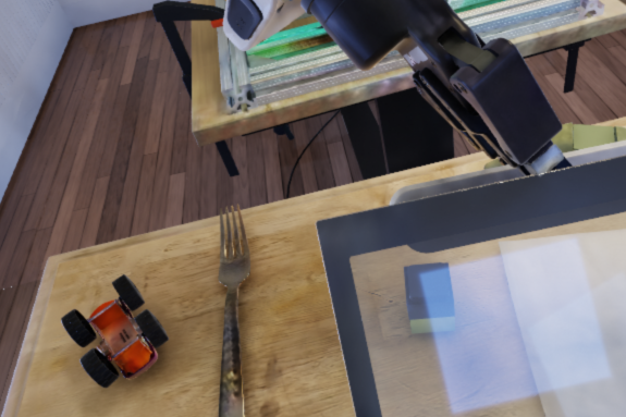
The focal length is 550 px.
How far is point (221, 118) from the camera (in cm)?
70.2
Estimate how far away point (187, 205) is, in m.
1.85
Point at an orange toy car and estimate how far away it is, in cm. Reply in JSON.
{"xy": [134, 355], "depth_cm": 38.3}
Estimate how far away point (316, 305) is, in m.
0.42
